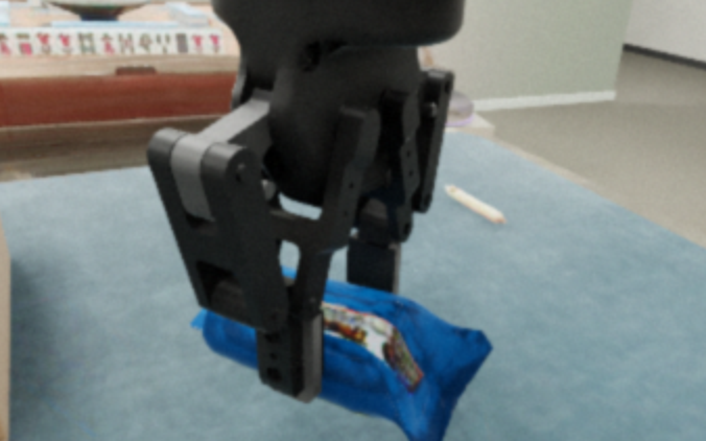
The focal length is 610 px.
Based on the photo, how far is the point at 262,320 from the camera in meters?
0.172

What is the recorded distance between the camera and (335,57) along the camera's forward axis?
0.568 ft

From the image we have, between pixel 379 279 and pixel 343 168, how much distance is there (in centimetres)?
8.2

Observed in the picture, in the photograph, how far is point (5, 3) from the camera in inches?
64.54

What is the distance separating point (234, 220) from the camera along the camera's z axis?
0.498ft

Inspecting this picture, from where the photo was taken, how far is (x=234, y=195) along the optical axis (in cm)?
15.0

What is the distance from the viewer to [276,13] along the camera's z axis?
15.8cm

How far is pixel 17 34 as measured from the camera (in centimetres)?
116.7

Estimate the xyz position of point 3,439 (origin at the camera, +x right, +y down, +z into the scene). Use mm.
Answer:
(-178, 114, 333)

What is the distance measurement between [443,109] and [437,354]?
9.9 centimetres

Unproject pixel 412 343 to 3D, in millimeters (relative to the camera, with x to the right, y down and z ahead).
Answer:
(23, 46, 221)

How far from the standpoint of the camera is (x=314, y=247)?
187 millimetres

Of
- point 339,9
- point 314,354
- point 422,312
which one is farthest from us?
point 422,312

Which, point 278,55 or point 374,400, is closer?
point 278,55

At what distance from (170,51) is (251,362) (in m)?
1.166

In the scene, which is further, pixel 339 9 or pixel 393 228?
pixel 393 228

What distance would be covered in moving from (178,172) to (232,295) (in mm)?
43

